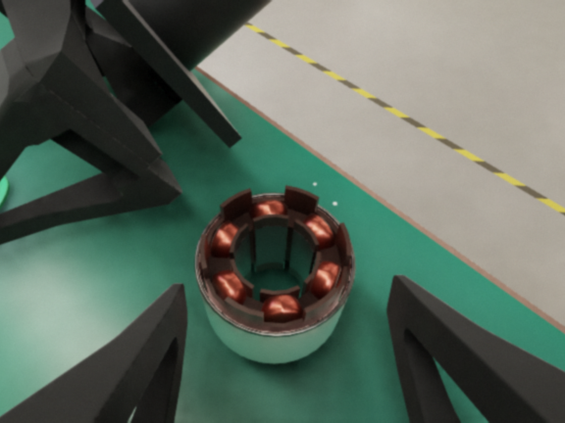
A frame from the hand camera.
Q: What's the camera depth reading for the copper wound silver stator at pixel (255, 234)? Reply in plain English.
A: The camera's distance to the copper wound silver stator at pixel (255, 234) comes out to 12.8 centimeters.
Q: Assess if point (116, 388) is at a larger distance from the camera than point (335, 142).
A: no
Q: Based on this photo, what's the distance between point (426, 216) and the copper wound silver stator at pixel (255, 234)? Reply in plain English.
A: A string stretched from point (426, 216) to the copper wound silver stator at pixel (255, 234) would measure 100.6 centimeters.
Q: Point (304, 387) is how far from the camera? Reply in plain English.
A: The depth of point (304, 387) is 13.4 centimeters.
Q: Please report the distance between the lens and point (443, 294). Reply in plain English.
A: Measured from the camera, point (443, 294) is 15.4 centimeters away.
Q: what's the real distance point (443, 294) to point (304, 387)
Reply in plain English.
A: The straight-line distance between point (443, 294) and point (304, 387) is 6.0 centimeters.
Q: I wonder if point (451, 157) is further away from the camera than point (197, 111).
A: yes
Q: What's the camera depth reading for point (426, 216)? Reply in plain English.
A: The range from the camera to point (426, 216) is 106.7 centimeters.
